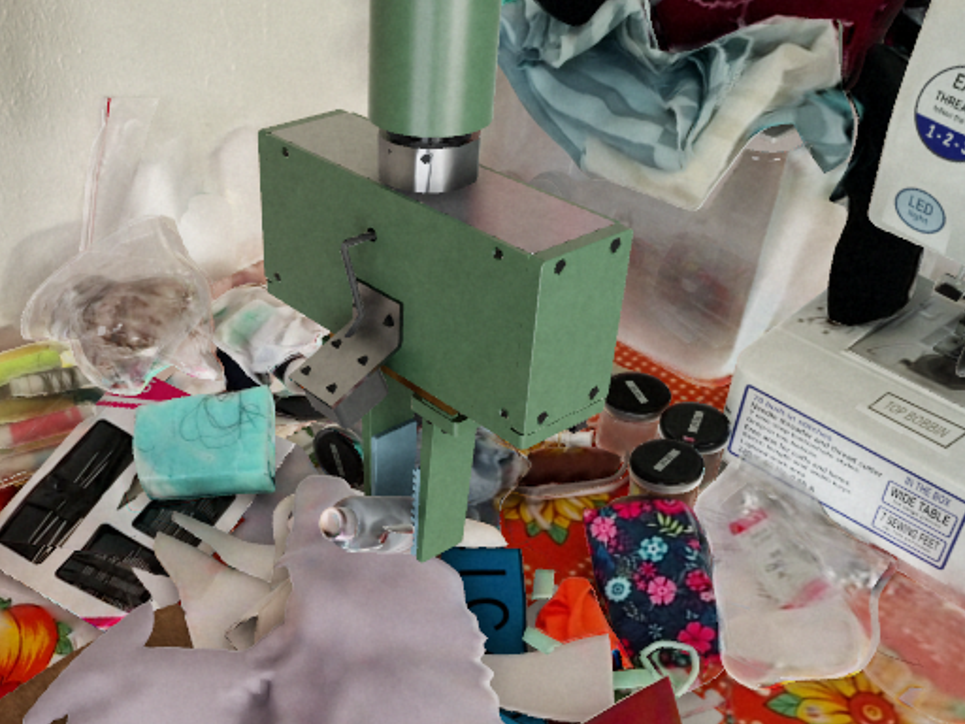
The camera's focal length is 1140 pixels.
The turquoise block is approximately 8.3 centimetres in width.
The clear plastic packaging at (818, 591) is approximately 9.4 centimetres in width.
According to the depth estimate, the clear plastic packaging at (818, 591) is 61.1 centimetres from the camera.
